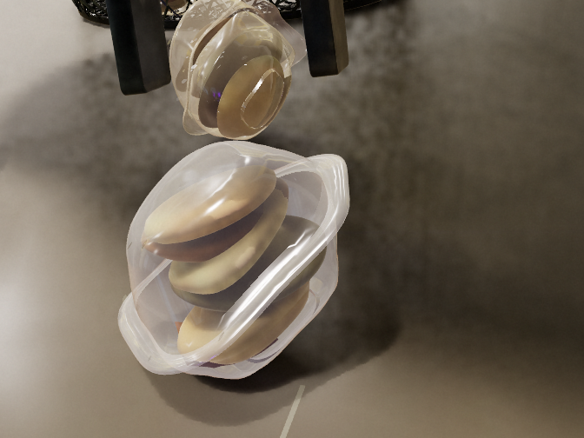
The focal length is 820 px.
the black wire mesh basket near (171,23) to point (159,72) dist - 12.1 cm
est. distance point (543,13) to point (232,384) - 22.8 cm
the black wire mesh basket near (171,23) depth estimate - 34.3 cm
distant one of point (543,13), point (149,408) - Point (543,13)
